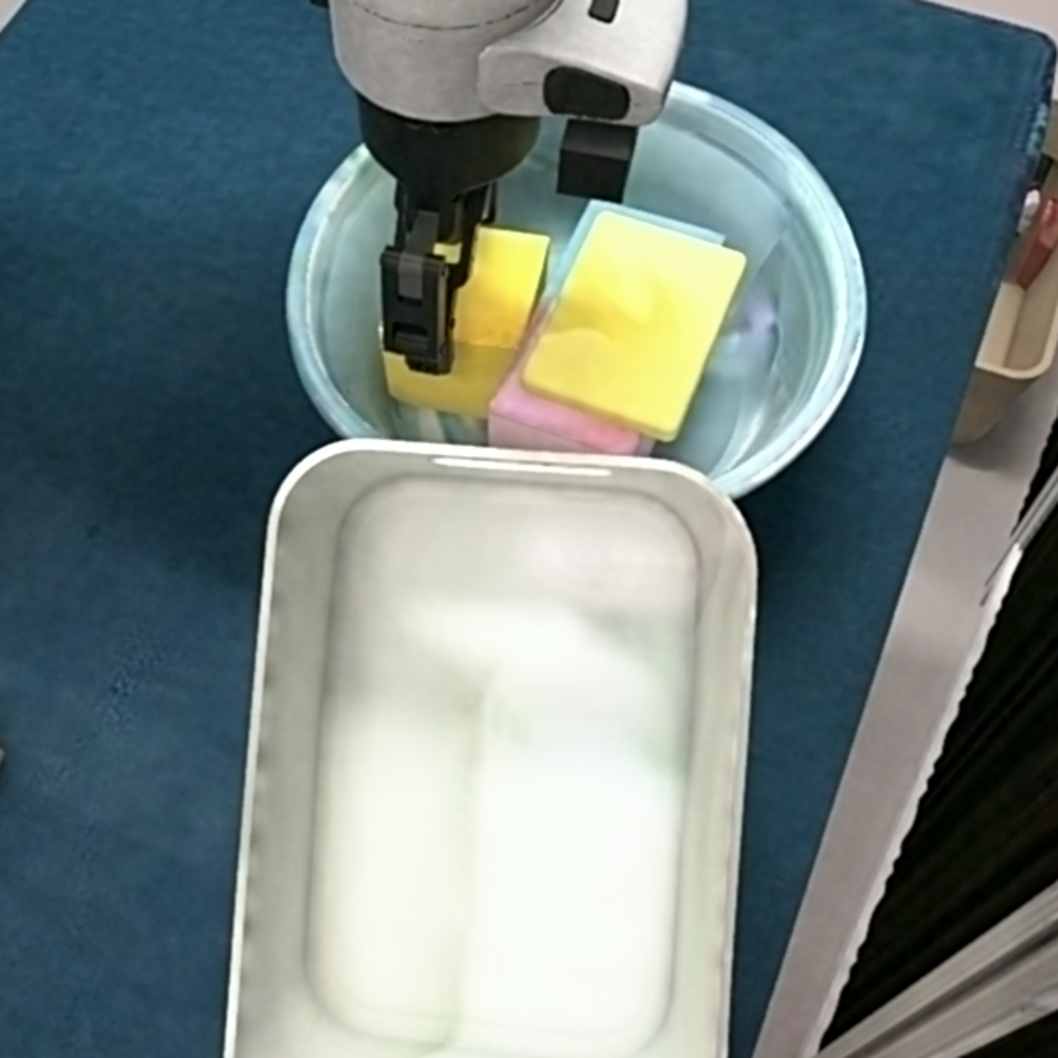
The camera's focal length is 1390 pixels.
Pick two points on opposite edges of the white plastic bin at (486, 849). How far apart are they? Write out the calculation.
Physical span ≈ 16.8 cm
Edge pixels: (244, 804), (739, 837)
Span in the image = √((739 - 244)² + (837 - 804)²) = 496 px
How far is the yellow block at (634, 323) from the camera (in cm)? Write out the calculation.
Physical span ≈ 7.3 cm
Edge pixels: (561, 293), (710, 355)
Span in the image = √((710 - 561)² + (355 - 293)²) = 161 px
Depth = focal length · physical span / span in the image = 1390 · 7.3 / 161 = 63.0 cm
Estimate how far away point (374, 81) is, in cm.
50.4
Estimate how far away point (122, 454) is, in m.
0.704
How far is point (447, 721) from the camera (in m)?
0.557
